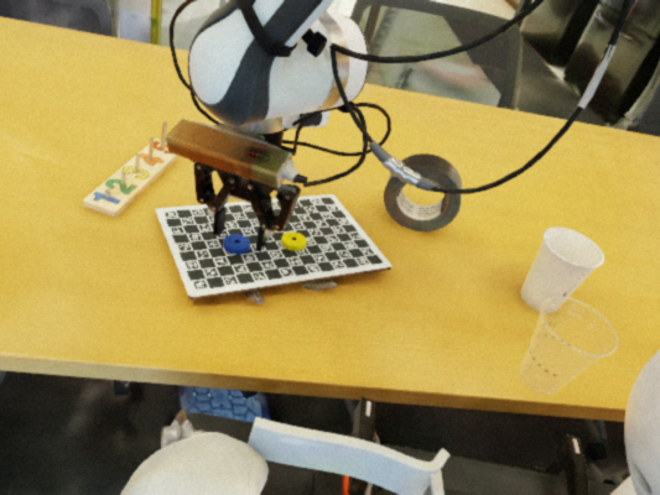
The range from the camera to the clear plastic cup at (x=576, y=337) is 737 millimeters.
In this photo, of the point at (x=104, y=270) and the wooden number board at (x=149, y=161), the more distant one is the wooden number board at (x=149, y=161).
Comparing how far the point at (x=177, y=459) and the white cup at (x=554, y=260) are from the camera, the nearer is the point at (x=177, y=459).
The white cup at (x=554, y=260) lies at a distance from the white rounded shell at (x=190, y=469) of about 607 millimeters.
